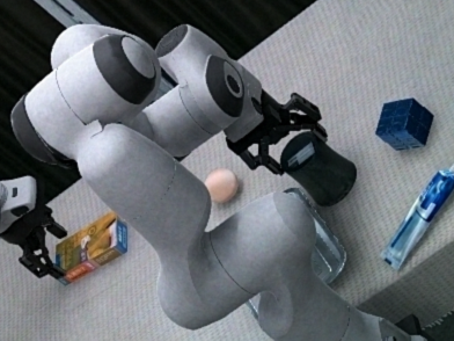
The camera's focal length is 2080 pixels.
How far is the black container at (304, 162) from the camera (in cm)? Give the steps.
Real span ≈ 12.7 cm
Edge pixels: (290, 139), (346, 194)
Span in the image = sqrt((346 - 290)^2 + (194 - 139)^2) = 78 px
Distance = focal length * real span / span in the image = 2080 * 12.7 / 78 = 338.7 cm
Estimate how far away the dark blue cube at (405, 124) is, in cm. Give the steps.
Real span ≈ 8.2 cm
Edge pixels: (379, 117), (429, 131)
Span in the image = sqrt((429 - 379)^2 + (131 - 117)^2) = 52 px
Distance = focal length * real span / span in the image = 2080 * 8.2 / 52 = 328.0 cm
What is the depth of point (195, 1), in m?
4.147
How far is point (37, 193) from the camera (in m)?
3.692
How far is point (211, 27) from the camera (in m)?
4.187
